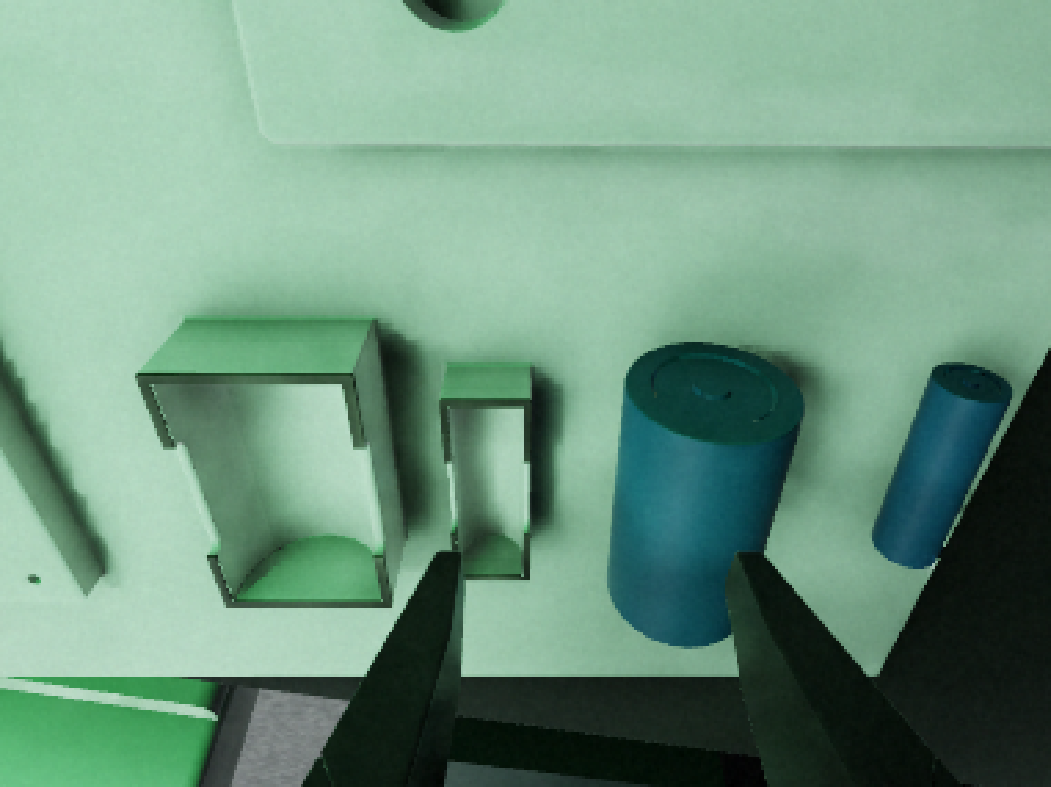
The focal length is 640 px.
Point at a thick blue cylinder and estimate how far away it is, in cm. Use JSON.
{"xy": [704, 454], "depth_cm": 10.9}
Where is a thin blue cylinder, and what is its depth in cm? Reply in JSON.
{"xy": [936, 495], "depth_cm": 14.0}
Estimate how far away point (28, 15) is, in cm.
10.2
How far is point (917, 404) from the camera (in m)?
0.144
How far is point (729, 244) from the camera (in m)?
0.123
